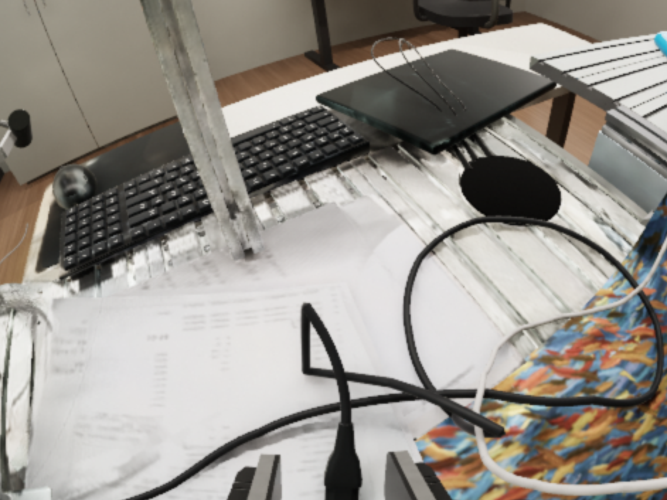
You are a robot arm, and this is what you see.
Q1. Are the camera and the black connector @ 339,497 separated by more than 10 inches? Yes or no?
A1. no

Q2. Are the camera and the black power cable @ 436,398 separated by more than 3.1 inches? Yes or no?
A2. yes

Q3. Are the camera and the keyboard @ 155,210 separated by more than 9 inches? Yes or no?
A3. yes

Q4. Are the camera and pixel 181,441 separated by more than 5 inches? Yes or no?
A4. yes

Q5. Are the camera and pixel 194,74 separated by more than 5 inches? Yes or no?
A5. yes

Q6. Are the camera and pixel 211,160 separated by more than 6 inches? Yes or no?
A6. yes

